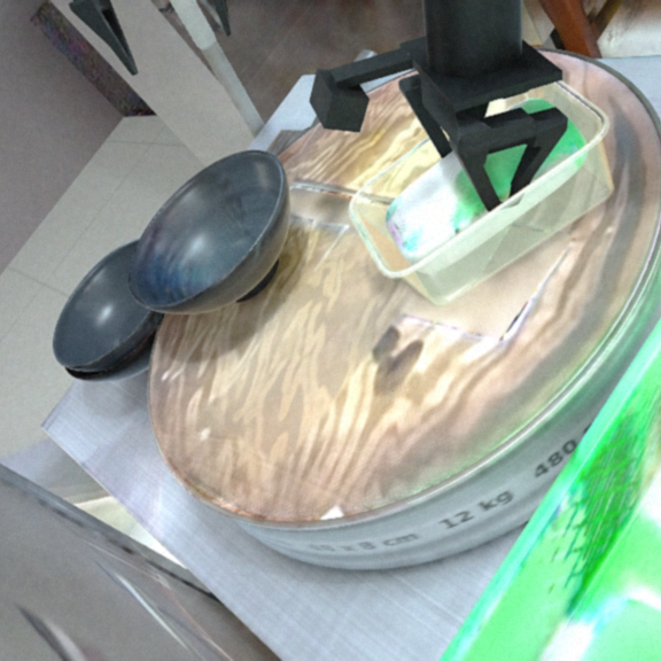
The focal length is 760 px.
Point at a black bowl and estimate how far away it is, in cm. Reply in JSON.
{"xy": [175, 264], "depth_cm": 75.0}
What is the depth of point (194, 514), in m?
0.71
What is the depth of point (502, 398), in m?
0.48
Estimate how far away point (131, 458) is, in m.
0.82
